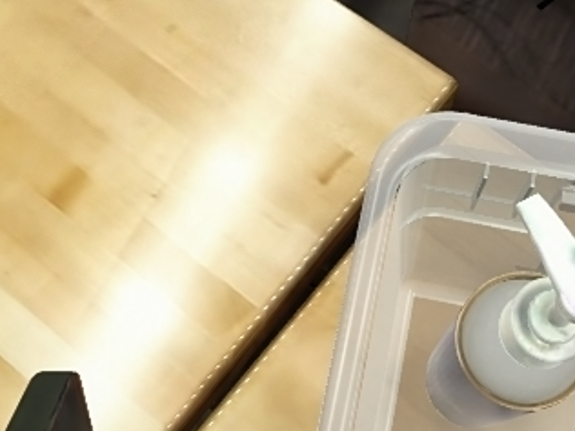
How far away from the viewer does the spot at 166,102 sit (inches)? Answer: Roughly 18.2 inches from the viewpoint.
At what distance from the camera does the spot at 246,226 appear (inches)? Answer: That's 17.1 inches.
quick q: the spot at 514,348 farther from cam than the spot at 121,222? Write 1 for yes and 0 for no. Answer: 0
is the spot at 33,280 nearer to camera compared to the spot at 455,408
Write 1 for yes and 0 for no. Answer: 0
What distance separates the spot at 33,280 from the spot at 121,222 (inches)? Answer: I get 2.2 inches.
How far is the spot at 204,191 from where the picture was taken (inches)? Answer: About 17.4 inches.
